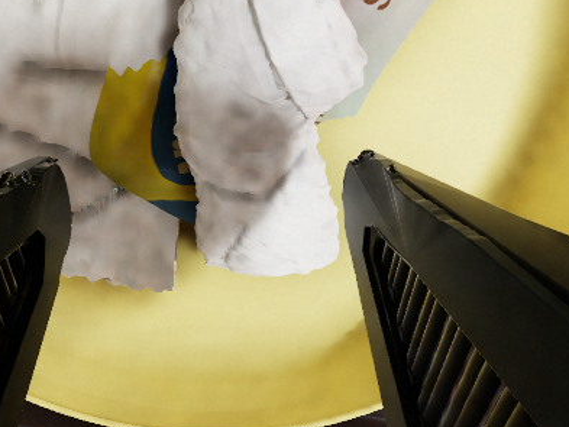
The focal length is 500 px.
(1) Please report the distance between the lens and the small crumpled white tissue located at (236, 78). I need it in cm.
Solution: About 9.2 centimetres from the camera.
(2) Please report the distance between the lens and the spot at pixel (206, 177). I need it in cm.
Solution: About 10.3 centimetres from the camera.
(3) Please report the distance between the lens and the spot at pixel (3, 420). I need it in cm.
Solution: About 6.5 centimetres from the camera.
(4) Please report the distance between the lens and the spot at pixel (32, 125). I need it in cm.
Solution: About 10.5 centimetres from the camera.
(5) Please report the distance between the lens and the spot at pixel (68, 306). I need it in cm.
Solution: About 13.7 centimetres from the camera.
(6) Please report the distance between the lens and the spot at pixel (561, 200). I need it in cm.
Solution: About 11.0 centimetres from the camera.
